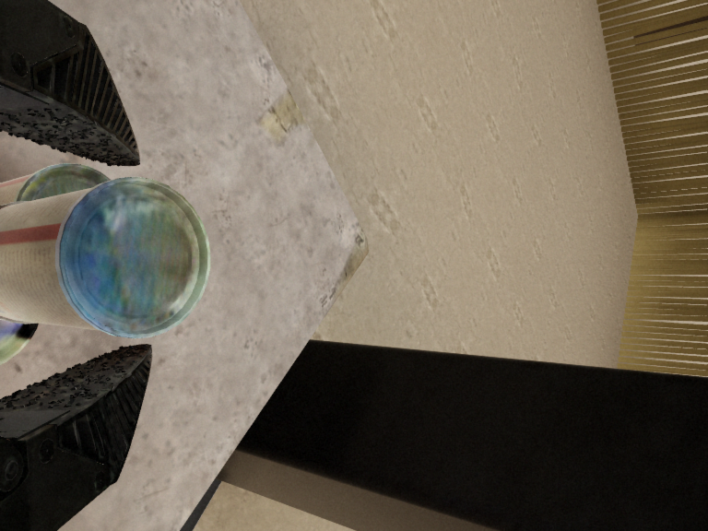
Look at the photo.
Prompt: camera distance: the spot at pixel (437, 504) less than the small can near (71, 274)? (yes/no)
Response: no

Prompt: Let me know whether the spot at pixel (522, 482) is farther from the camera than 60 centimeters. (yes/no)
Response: no

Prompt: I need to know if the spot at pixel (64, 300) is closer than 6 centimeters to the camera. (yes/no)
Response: no

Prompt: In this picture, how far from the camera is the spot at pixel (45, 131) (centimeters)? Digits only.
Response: 14.9

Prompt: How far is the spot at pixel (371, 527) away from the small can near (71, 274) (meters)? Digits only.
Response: 0.504

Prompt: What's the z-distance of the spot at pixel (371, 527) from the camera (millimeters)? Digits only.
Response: 561

